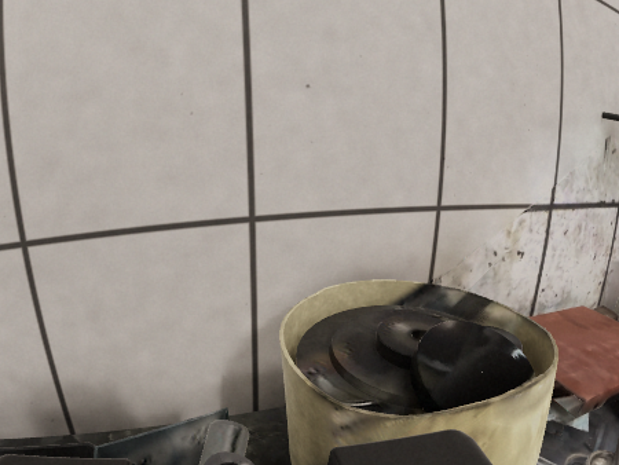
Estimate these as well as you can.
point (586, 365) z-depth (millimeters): 407
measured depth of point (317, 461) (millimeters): 258
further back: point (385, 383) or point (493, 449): point (385, 383)
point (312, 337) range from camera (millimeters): 355
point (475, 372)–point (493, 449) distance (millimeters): 59
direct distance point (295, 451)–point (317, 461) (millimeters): 41
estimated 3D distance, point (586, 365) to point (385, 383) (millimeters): 298
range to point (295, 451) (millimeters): 294
